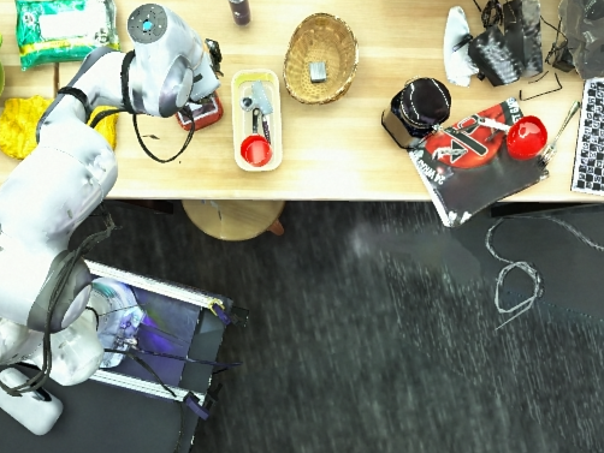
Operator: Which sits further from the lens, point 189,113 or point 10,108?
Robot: Point 10,108
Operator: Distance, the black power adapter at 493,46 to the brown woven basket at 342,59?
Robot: 0.37 m
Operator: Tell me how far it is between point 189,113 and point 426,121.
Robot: 0.51 m
